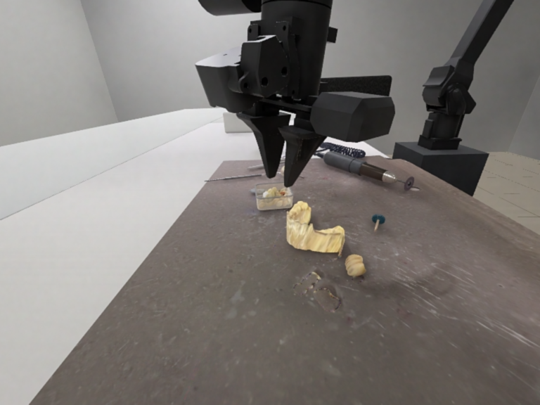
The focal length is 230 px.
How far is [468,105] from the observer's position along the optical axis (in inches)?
19.16

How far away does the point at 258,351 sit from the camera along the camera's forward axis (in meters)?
0.14

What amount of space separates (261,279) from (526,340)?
17.0 cm

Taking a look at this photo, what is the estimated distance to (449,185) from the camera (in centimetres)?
33.8

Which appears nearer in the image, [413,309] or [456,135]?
[413,309]

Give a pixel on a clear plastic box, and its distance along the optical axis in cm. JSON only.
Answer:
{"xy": [285, 202], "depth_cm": 28.8}

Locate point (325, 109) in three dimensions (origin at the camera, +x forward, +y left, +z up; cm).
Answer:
(16.1, -3.9, 6.6)

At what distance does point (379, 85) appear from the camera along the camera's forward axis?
3.988 ft

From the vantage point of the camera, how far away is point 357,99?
0.494 ft

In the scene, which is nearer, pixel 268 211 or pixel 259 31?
pixel 259 31

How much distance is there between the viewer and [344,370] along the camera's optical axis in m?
0.13

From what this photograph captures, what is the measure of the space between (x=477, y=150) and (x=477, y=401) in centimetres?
60.0

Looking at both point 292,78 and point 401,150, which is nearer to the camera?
point 292,78

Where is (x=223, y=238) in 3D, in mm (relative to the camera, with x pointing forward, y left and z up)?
(245, 49, -38)

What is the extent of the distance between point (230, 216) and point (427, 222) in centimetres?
22.8

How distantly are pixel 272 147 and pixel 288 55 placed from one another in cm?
10.0

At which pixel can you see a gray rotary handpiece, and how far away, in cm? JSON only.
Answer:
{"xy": [353, 168], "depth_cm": 39.1}

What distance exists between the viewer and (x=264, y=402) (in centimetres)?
11.4

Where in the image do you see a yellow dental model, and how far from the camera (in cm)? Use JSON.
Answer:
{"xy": [300, 232], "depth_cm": 21.2}

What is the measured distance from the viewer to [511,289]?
0.17 meters
